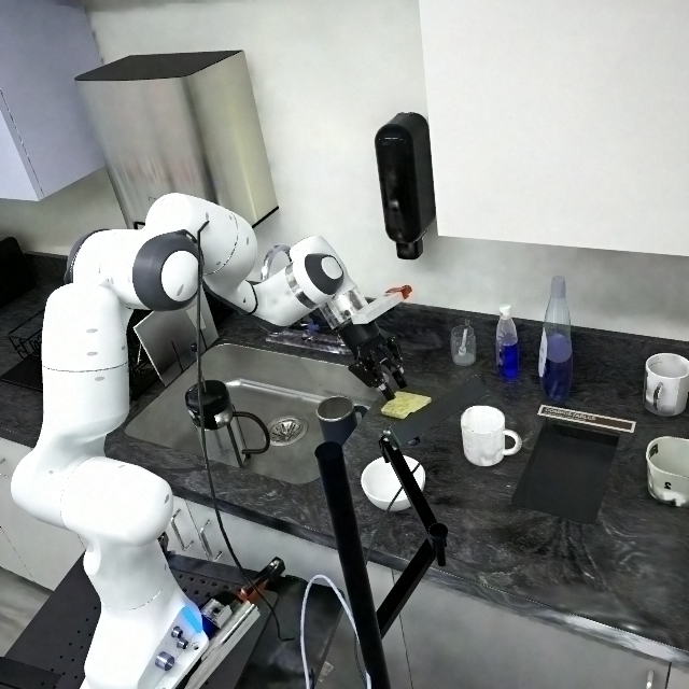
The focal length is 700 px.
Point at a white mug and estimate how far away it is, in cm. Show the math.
Position in the image: (476, 444)
Edges: (472, 407), (500, 460)
Size in pixels = sqrt((500 - 472)^2 + (460 - 407)^2) = 60 px
True size ≈ 11.3 cm
Distance = focal length * true size / size in pixels = 700 * 11.3 / 60 = 131.8 cm
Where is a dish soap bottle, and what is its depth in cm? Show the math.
Position in the image: (554, 384)
Edges: (539, 348), (571, 348)
Size in pixels = 571 - 539 = 32 px
True size ≈ 6.5 cm
Distance = focal length * true size / size in pixels = 700 * 6.5 / 32 = 142.2 cm
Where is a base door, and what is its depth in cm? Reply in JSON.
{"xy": [13, 560], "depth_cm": 221.7}
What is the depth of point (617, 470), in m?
1.265
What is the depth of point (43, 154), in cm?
157.9
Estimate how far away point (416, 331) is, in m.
1.676
